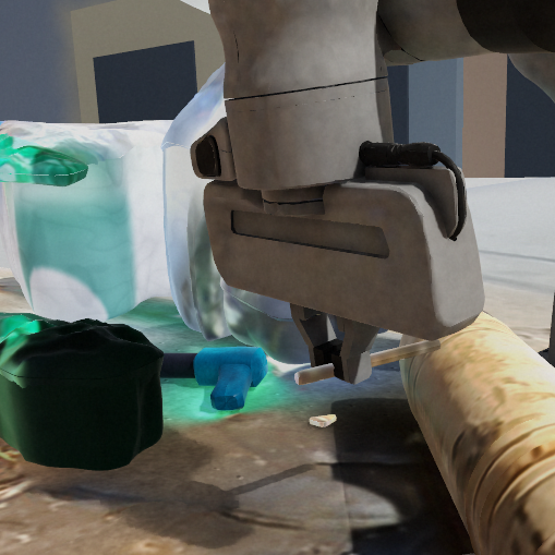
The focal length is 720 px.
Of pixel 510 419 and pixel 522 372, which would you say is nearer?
pixel 510 419

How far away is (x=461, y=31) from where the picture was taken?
37.0 cm

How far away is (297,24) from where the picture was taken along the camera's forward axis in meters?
0.345

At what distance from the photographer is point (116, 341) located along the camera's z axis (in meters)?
0.577

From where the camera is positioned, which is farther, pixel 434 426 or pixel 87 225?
pixel 87 225

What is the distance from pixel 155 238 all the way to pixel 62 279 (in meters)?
0.229

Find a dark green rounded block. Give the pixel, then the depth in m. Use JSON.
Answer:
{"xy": [62, 411], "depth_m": 0.556}

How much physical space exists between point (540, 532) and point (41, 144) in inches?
35.92

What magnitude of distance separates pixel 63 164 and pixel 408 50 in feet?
2.164

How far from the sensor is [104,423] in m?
0.551

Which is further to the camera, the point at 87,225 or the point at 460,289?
the point at 87,225

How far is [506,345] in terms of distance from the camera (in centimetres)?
48.5

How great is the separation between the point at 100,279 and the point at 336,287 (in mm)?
736

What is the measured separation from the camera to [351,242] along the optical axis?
370 millimetres

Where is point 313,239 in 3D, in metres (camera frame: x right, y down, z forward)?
(0.020, -0.020, 0.396)

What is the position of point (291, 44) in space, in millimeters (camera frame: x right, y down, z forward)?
(7, -110, 348)

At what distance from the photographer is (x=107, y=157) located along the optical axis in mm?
1074

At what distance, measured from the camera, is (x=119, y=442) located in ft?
1.842
